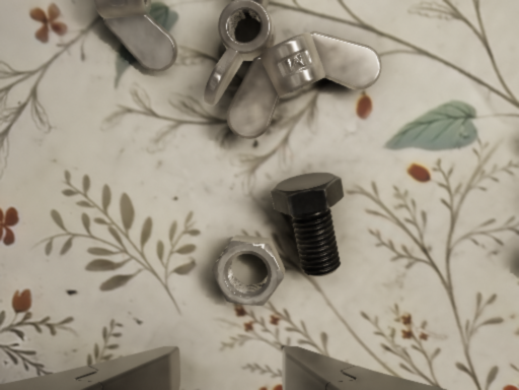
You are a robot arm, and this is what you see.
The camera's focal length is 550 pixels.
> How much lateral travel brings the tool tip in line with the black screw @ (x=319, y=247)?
Best guess: 2.8 centimeters right.
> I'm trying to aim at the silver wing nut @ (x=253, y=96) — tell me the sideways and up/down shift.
Approximately 0.5 centimeters right and 6.6 centimeters up.
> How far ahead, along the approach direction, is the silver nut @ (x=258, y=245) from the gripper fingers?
Still 5.7 centimeters.
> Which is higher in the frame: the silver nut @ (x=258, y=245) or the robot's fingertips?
In the frame, the silver nut @ (x=258, y=245) appears higher than the robot's fingertips.
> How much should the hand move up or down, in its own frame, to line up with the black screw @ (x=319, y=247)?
The gripper should go 1.5 centimeters up.
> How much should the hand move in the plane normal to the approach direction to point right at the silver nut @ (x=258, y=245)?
The gripper should go 0.7 centimeters right and 1.4 centimeters up.
